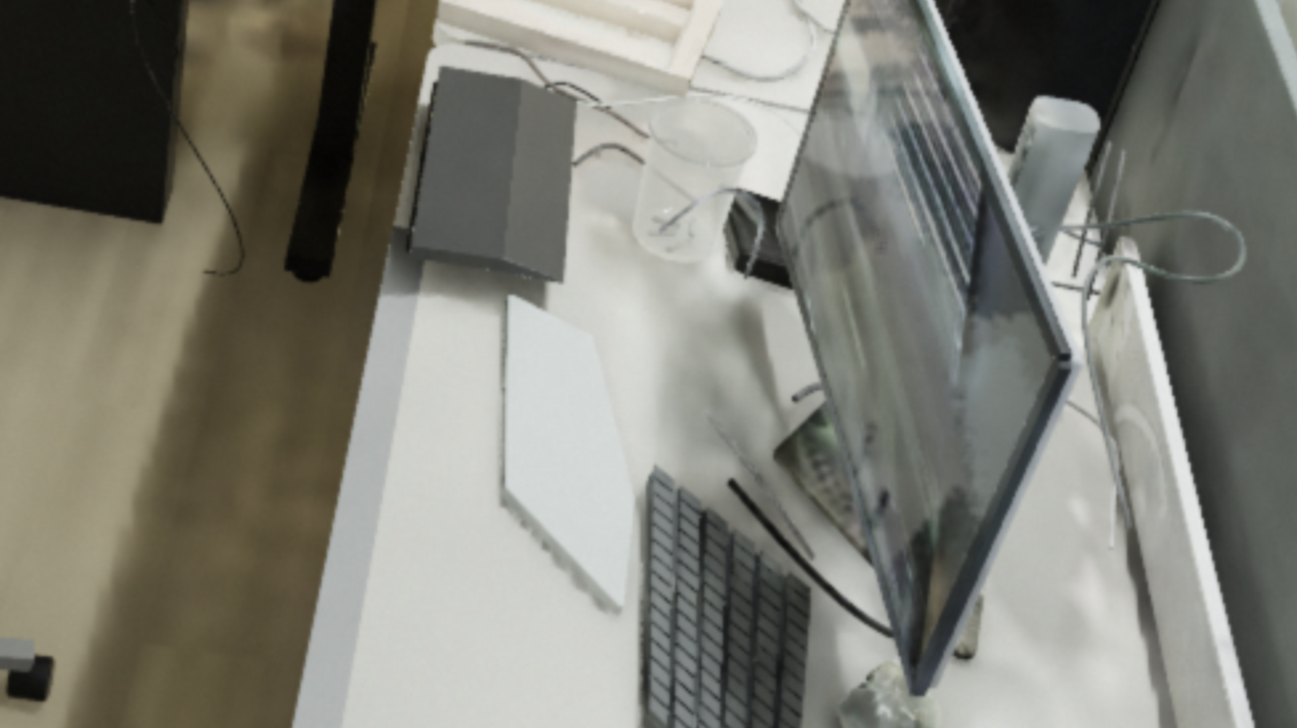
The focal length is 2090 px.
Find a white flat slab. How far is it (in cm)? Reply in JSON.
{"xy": [559, 487], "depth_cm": 181.6}
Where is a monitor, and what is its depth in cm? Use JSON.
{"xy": [902, 453], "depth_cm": 167.2}
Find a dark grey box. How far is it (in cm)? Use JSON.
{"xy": [516, 166], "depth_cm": 208.2}
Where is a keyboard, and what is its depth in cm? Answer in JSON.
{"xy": [729, 644], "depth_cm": 171.6}
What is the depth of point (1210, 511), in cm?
190.8
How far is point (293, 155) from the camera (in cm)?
325.0
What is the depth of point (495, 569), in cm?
174.5
